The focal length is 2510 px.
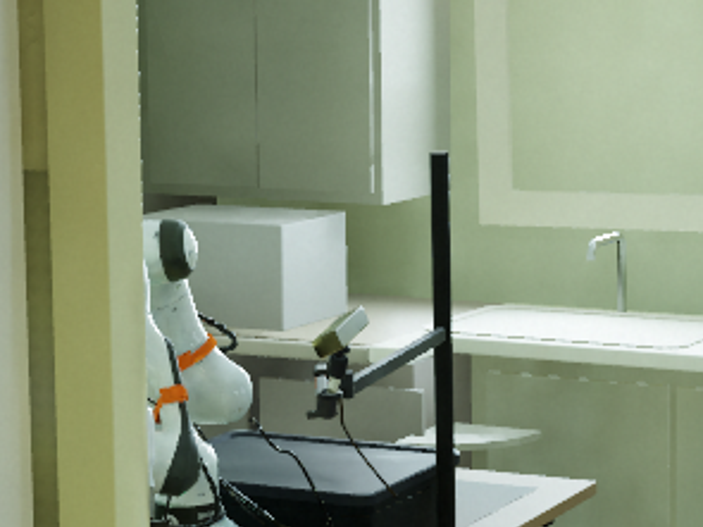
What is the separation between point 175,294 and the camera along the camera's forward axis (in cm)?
421.3

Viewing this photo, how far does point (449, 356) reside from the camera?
457.0 cm

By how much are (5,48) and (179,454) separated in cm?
92.1

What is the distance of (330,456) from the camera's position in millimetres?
4737

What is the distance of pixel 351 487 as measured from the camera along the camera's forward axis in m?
4.503

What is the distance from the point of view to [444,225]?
4534 millimetres

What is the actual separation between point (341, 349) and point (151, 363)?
0.391 metres

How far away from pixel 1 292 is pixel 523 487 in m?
2.183

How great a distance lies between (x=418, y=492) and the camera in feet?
15.072

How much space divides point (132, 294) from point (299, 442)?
5.616 feet

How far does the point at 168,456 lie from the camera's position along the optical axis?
3872mm

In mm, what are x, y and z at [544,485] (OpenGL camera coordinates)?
(400, -459, -5195)

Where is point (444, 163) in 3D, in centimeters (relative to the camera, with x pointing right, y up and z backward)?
(16.7, 18.0, -451.9)

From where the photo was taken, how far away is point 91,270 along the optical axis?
317.2cm

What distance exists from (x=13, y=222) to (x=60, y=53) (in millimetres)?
225

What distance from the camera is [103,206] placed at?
3.151m

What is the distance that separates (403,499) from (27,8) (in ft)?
5.386

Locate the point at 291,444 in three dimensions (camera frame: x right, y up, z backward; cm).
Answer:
(-11.5, -35.0, -486.2)
